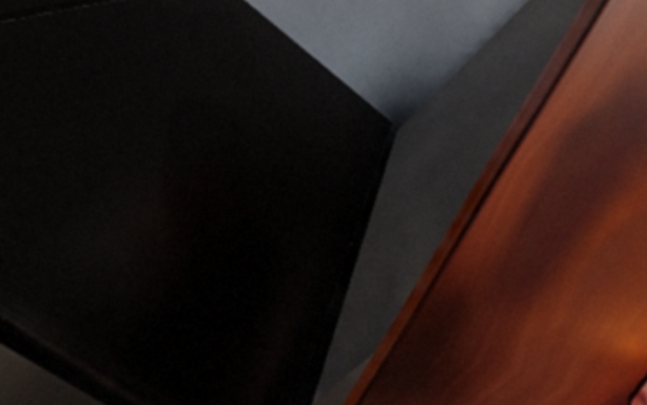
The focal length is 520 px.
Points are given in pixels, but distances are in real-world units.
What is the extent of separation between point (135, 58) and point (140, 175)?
17.4 cm

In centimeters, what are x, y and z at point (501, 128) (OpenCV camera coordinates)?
(17.6, -7.2, 48.8)

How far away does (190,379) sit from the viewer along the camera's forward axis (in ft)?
1.312

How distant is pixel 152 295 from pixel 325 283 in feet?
0.546

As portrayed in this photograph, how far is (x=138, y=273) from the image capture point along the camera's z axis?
432 millimetres

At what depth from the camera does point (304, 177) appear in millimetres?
646

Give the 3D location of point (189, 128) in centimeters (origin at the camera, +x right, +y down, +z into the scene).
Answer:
(-12.7, -8.0, 57.8)

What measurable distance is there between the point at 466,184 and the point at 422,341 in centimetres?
28.2

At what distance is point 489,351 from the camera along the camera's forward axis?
20.9 centimetres

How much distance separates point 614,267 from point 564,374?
5.3 centimetres

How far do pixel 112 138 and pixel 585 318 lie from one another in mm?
428

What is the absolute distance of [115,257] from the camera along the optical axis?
430mm

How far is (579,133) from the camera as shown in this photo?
6.24 inches

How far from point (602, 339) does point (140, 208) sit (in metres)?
0.373

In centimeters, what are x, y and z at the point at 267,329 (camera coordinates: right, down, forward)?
(-3.6, 9.6, 46.4)

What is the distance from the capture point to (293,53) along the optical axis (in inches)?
34.66

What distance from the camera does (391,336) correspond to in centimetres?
23.1

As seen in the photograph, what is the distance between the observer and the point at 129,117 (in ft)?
1.761
